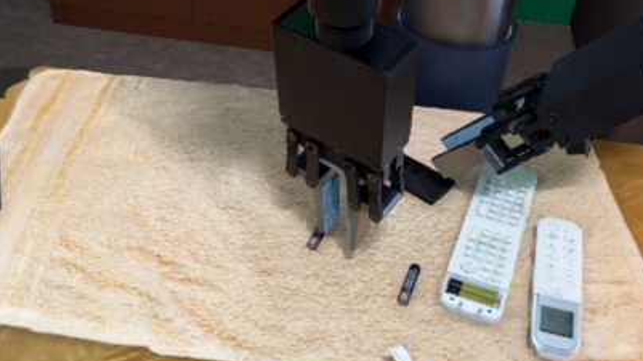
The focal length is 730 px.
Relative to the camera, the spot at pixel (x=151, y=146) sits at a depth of 77.7 cm.
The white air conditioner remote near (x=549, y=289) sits 63.0 cm from the camera.
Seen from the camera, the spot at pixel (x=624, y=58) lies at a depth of 56.2 cm.
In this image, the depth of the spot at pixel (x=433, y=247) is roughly 68.6 cm.
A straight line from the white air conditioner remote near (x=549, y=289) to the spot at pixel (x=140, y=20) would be 207.7 cm long.
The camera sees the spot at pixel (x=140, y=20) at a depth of 244.1 cm.
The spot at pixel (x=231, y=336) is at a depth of 59.8 cm.
